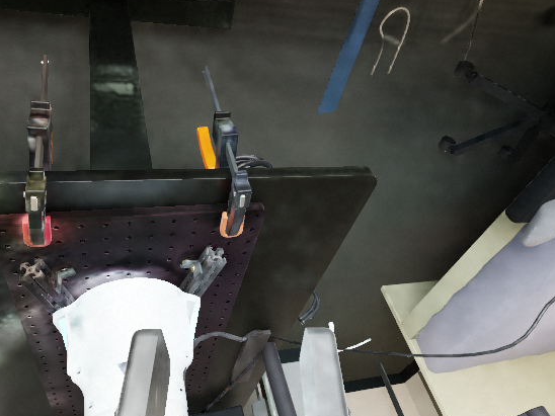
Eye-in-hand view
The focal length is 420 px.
> So how far away from us is the spot at x=194, y=296 in this picture?
A. 84.3 cm
B. 56.3 cm
B. 56.3 cm
> Tell me the distance between the camera and the spot at x=163, y=13.
A. 98.8 cm
B. 54.8 cm
C. 16.9 cm
D. 30.4 cm
A. 98.8 cm
> What distance is the spot at x=172, y=187 from the camera at?
A. 45.9 cm
B. 73.8 cm
C. 28.5 cm
A. 45.9 cm
> dist the spot at x=138, y=148 to the spot at x=368, y=120?
A. 249.2 cm
B. 117.1 cm
C. 529.9 cm
D. 55.1 cm
B. 117.1 cm
> Give me the depth of the spot at x=139, y=2.
A. 95.1 cm
B. 55.7 cm
A. 95.1 cm
> What is the depth value of the spot at x=285, y=172?
A. 50.8 cm
B. 28.2 cm
C. 91.5 cm
A. 50.8 cm
